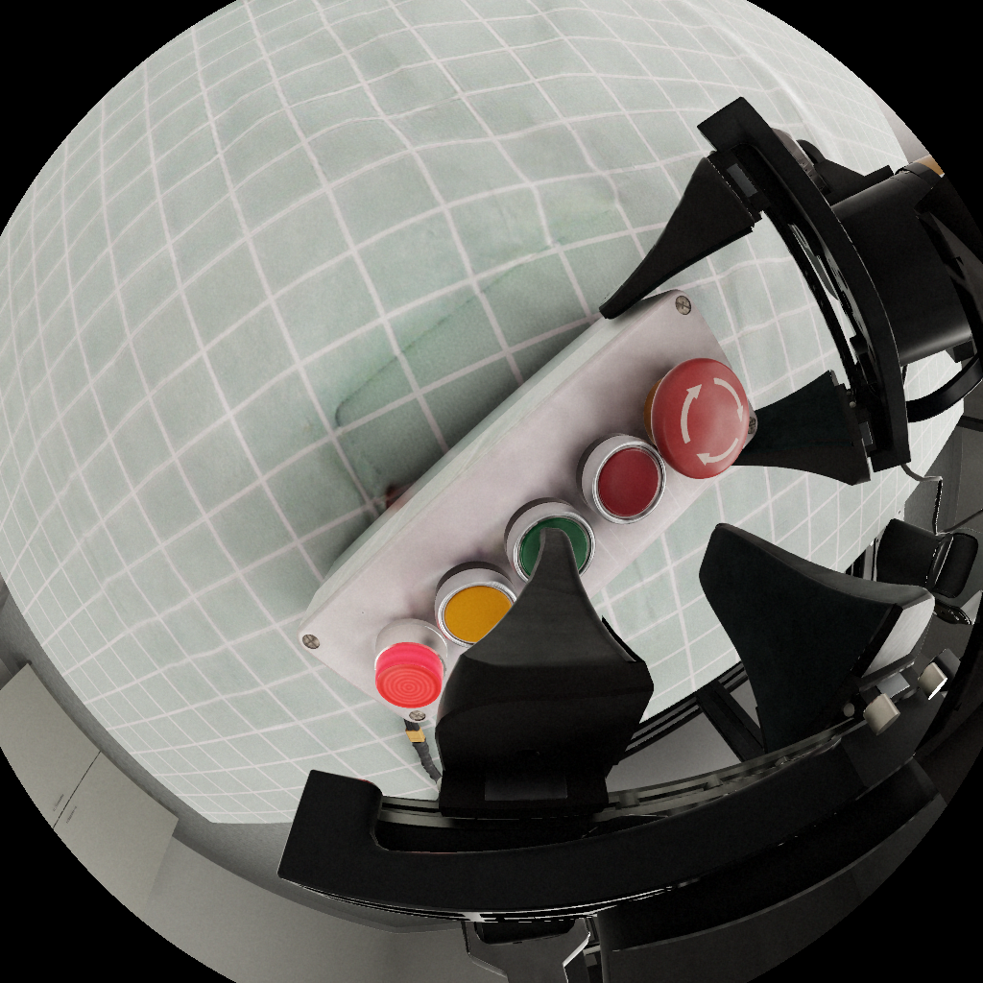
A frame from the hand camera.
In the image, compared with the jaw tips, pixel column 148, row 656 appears lower.
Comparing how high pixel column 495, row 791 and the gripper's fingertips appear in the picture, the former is lower.
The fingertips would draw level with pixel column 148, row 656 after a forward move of 0.7 inches.
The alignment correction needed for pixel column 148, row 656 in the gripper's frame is 11.7 inches left and 4.8 inches down.
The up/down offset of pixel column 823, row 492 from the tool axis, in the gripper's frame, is 1.1 inches down.
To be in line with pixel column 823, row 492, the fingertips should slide 8.3 inches right.
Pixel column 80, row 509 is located 12.7 inches from the end effector's fingertips.
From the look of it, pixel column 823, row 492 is 8.6 inches from the camera.
